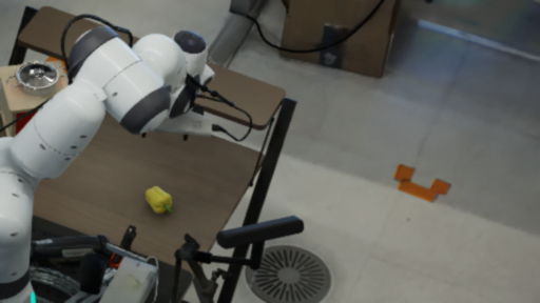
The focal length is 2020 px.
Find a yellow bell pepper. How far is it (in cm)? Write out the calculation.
Location: (159, 197)
Opposite edges: (158, 187), (158, 213)
Span in pixels = 213 - 187 = 26 px
True span: about 6.1 cm
Depth = focal length * true span / span in pixels = 2020 * 6.1 / 26 = 473.9 cm
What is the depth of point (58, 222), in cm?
448.0
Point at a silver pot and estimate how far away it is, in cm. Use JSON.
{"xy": [34, 91], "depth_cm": 458.9}
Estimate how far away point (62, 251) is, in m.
4.25
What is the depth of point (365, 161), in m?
5.77
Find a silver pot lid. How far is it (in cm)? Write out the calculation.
Location: (33, 78)
Opposite edges: (16, 74), (58, 74)
Span in pixels = 58 - 16 = 42 px
True span: about 9.7 cm
Depth = focal length * true span / span in pixels = 2020 * 9.7 / 42 = 466.5 cm
